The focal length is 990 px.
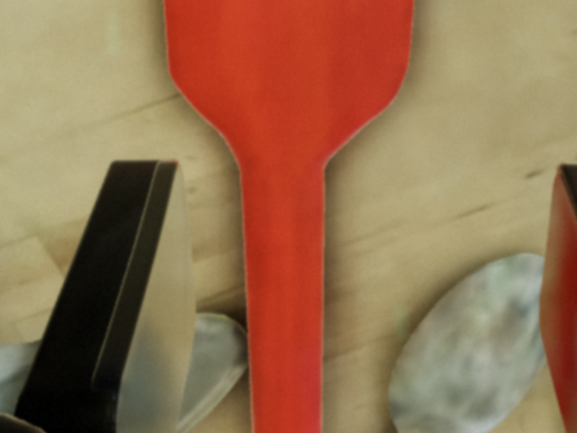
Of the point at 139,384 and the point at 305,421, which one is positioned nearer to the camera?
the point at 139,384

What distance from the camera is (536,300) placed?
0.267 m

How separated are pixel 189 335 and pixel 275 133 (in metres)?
0.128

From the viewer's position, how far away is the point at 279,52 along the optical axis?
0.220m

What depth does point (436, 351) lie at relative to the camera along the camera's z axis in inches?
10.54

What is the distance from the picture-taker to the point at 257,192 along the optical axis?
239 mm

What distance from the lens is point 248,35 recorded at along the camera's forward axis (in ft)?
0.713

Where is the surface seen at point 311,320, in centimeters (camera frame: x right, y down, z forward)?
(0.6, 2.7, 26.1)

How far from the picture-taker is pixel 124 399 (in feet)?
0.242

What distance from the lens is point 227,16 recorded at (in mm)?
215

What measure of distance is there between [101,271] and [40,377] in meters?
0.013

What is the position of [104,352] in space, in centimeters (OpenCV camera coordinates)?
(-1.4, 1.0, 7.5)

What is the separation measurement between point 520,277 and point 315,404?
6.7 centimetres

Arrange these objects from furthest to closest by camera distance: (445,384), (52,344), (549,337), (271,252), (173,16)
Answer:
(445,384)
(271,252)
(173,16)
(549,337)
(52,344)

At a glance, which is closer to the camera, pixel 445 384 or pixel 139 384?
pixel 139 384

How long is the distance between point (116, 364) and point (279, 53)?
6.07 inches

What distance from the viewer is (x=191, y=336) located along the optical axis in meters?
0.107

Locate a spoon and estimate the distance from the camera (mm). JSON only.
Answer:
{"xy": [444, 388], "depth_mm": 270}
